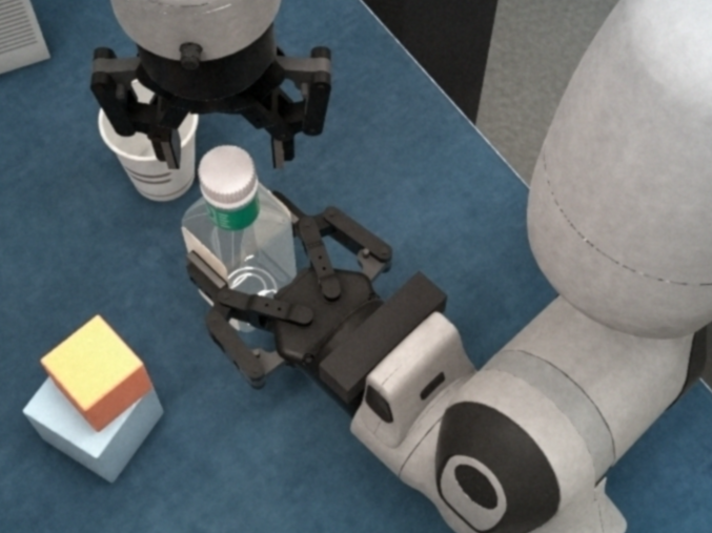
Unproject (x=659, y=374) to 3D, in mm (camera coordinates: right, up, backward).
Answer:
(179, -64, -728)

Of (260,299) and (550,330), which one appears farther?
(260,299)

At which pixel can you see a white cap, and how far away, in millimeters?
(232,168), 792 millimeters

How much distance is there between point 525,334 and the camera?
2.437ft

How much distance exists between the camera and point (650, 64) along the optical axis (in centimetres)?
43.2

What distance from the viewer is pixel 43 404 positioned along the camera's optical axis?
0.867 meters

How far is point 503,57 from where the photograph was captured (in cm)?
197.2

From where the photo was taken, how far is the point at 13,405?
93.6 cm

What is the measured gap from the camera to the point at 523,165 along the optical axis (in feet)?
6.196

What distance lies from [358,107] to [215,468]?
332mm

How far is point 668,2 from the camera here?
0.430m

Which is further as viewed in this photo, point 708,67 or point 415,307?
point 415,307

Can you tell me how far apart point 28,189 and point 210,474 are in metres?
0.287

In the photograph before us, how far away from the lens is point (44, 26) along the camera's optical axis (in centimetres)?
108.2

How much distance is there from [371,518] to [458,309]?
0.180 m

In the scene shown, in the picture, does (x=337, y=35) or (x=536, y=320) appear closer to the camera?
(x=536, y=320)

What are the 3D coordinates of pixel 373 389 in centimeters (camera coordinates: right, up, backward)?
(1.1, -7.6, -76.2)

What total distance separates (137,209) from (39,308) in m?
0.112
